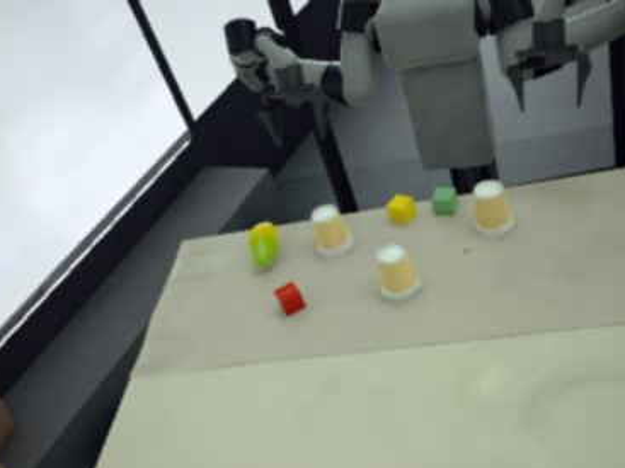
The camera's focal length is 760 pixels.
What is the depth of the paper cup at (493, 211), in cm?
137.1
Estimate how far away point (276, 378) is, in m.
1.272
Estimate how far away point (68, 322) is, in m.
2.377
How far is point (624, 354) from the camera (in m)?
1.099
